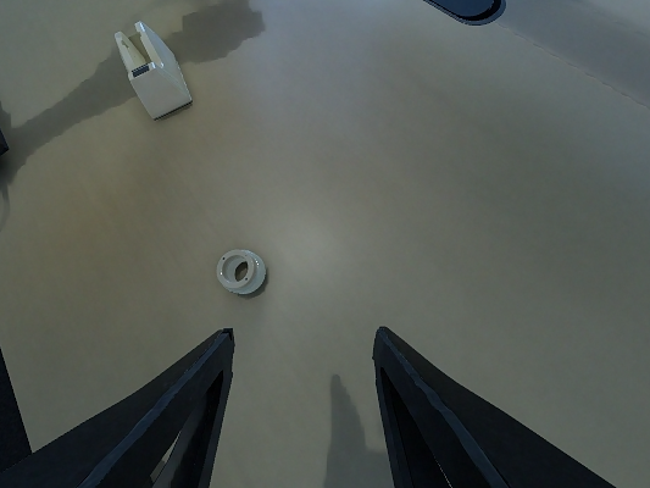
The white tape dispenser at (143, 51) is how far from the camera?
It's 34.0cm away.
Give me the depth of the white tape roll at (260, 270).
It's about 24.1cm away.
Depth reading at pixel (600, 18)?
About 30.2cm.
Report the depth value at pixel (148, 380).
Depth: 23.9cm.
What's the depth to pixel (235, 21)?
Depth: 36.4cm.
Which object, pixel (366, 250) or pixel (305, 65), has more distance to the camera?
Pixel (305, 65) is the farther one.
What's farther from the viewpoint: pixel (628, 187) or pixel (405, 383)?
The farther one is pixel (628, 187).
The white tape dispenser at (143, 51) to the white tape roll at (260, 270), how far?
Looks like 37.4cm.
